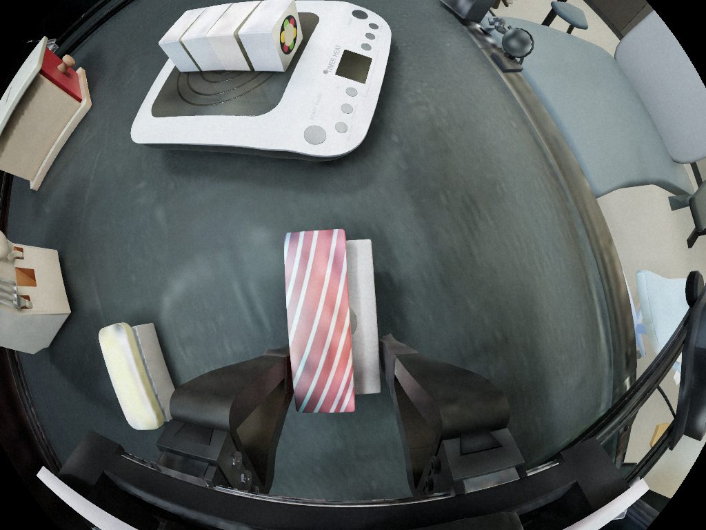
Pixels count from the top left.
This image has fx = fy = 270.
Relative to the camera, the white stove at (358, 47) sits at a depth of 5.9in.
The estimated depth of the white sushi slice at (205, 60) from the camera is 5.1in.
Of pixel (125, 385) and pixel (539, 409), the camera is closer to pixel (125, 385).
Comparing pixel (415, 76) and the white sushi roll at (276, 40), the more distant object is pixel (415, 76).
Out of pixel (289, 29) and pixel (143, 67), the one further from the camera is pixel (143, 67).
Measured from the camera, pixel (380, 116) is 6.9in away.
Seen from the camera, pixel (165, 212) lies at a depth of 6.8in.
